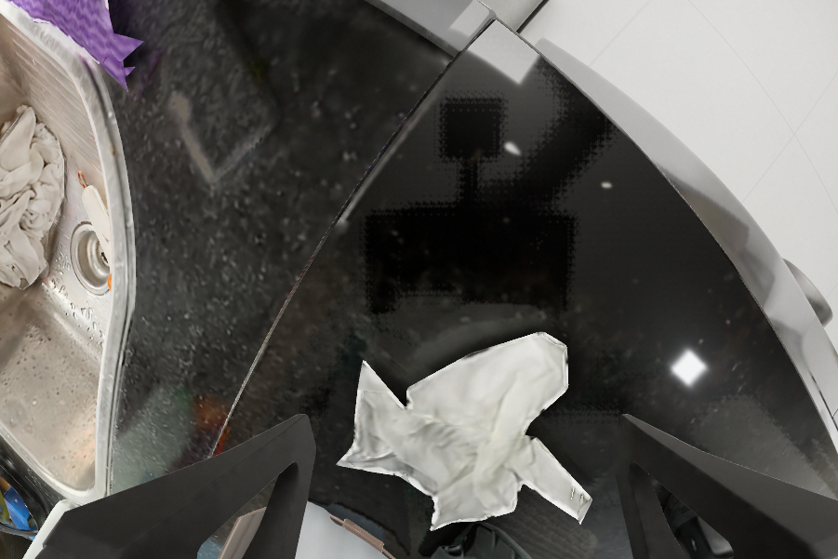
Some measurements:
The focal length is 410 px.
To line the gripper up with the purple wavy cloth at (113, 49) in its own frame, it must move 0.142 meters up.
The sideways correction needed to align the end effector with the crumpled paper at (488, 417) is 0.009 meters to the right.
From the end effector fingertips to pixel (734, 341) it is 0.129 meters.
The forward distance from the fingertips along the gripper's pointing direction to the purple wavy cloth is 0.058 meters.
The gripper is lined up with pixel (407, 536) once it moves 0.032 meters to the left and 0.121 meters down.
The forward offset of the crumpled paper at (488, 417) from the gripper's fingertips along the gripper's axis is 0.022 meters.
Centering the tool tip on the purple wavy cloth calls for a sideways translation of 0.154 meters to the left.
